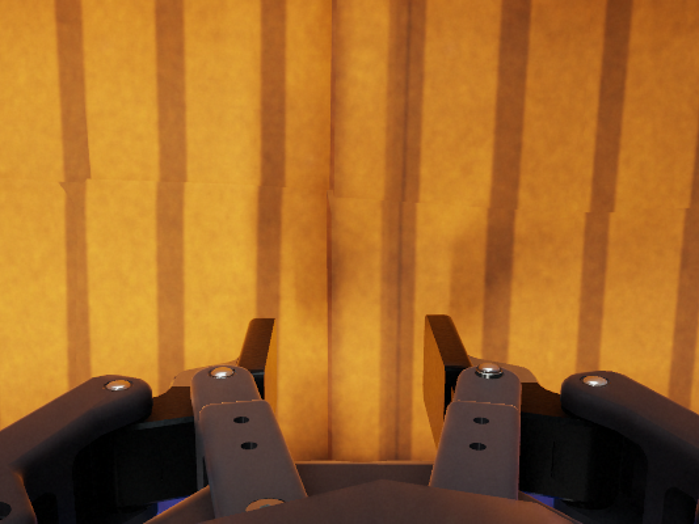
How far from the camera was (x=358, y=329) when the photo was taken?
0.232 m

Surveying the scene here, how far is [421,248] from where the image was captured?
0.745ft

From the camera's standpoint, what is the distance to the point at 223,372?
161 mm

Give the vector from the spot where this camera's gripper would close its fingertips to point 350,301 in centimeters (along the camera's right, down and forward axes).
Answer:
(0.0, -1.2, 2.0)

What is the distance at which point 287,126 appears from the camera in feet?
0.731

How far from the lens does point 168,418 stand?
0.510 ft

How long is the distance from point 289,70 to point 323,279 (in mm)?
55

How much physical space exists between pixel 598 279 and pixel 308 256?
0.253 ft

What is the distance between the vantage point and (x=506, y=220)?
226mm

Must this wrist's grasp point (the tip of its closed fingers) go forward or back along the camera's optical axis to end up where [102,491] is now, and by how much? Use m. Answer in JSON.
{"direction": "back", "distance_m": 0.055}

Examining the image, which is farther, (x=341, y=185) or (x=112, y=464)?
(x=341, y=185)

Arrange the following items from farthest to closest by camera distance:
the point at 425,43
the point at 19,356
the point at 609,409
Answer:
the point at 19,356, the point at 425,43, the point at 609,409

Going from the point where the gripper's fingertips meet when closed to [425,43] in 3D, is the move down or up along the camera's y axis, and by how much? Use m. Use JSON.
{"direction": "up", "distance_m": 0.077}

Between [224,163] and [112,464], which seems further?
[224,163]

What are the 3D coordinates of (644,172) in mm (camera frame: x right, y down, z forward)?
(76, -23, 224)

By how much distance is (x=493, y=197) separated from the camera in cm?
22.5

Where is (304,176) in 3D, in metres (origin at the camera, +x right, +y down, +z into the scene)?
(-0.012, -0.022, 0.226)

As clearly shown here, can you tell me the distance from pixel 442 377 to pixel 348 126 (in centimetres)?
7.6

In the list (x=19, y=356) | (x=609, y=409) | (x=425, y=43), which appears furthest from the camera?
(x=19, y=356)

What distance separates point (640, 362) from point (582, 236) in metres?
0.040

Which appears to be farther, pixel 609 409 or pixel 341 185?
pixel 341 185

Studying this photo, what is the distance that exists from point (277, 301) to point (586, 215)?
0.085 metres

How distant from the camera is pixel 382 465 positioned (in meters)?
0.133

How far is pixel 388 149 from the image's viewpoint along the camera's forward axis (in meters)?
0.221

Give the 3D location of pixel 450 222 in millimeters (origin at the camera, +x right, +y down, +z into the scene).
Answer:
(26, -10, 225)

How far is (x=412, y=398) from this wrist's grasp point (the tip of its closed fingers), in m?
0.035

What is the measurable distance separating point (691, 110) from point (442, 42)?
6.5 centimetres
